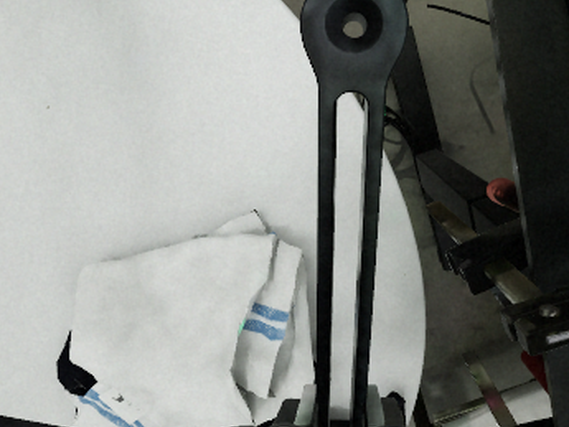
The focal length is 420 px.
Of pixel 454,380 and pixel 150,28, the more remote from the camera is pixel 454,380.
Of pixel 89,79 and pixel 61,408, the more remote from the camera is pixel 61,408.
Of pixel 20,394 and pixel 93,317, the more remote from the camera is pixel 20,394.
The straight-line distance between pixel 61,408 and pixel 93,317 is 0.181 m.
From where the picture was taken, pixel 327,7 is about 0.102 m away.
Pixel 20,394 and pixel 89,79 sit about 0.336 m from each other.
